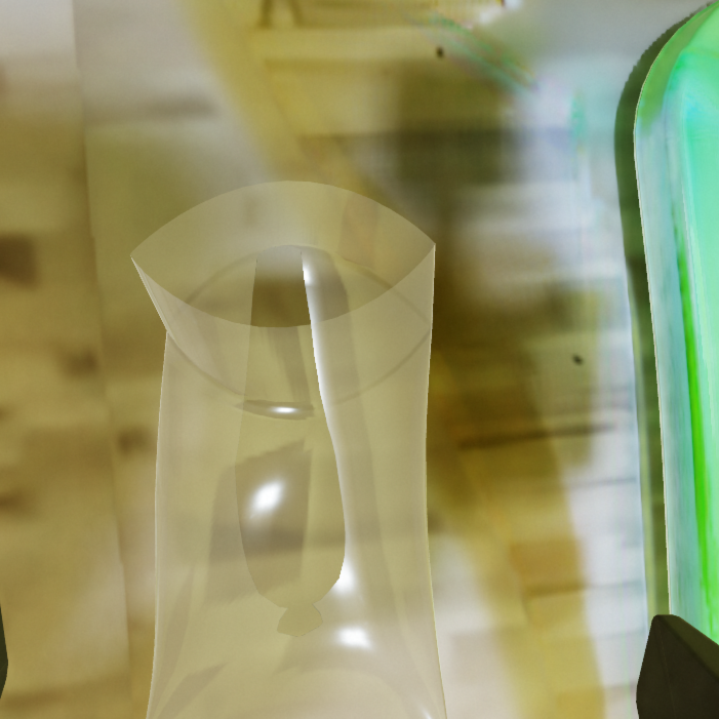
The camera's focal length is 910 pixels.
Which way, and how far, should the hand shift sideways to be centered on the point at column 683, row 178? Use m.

0.101 meters to the right

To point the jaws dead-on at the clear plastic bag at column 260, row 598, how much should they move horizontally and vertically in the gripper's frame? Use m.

0.030 meters to the left, 0.110 meters down

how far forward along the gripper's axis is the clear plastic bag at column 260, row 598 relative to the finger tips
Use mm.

136 millimeters

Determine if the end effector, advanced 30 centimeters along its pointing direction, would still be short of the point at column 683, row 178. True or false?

false

